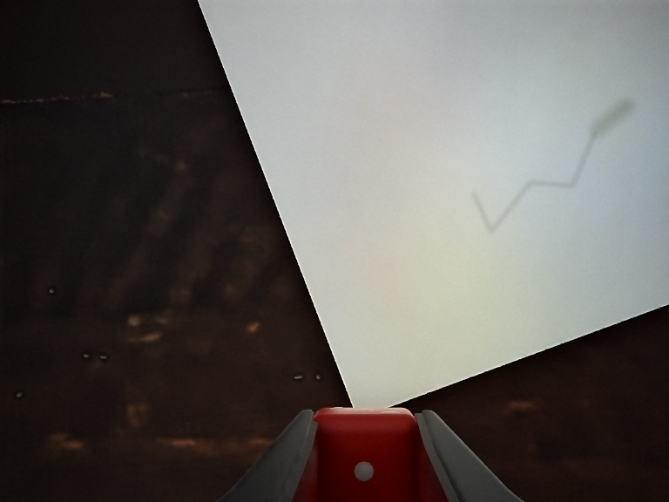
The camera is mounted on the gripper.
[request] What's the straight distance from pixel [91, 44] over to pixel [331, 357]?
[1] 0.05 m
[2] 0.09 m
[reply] [2] 0.09 m
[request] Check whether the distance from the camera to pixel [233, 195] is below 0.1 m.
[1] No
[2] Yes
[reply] [1] No
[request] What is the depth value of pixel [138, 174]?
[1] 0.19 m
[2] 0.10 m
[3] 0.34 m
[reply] [1] 0.19 m
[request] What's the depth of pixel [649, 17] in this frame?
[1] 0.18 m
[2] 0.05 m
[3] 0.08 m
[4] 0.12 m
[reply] [1] 0.18 m
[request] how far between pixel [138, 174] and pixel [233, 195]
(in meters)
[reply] 0.02 m.
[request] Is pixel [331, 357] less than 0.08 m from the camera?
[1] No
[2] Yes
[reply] [1] No
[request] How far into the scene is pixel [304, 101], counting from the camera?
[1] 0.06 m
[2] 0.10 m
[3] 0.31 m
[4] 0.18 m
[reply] [4] 0.18 m
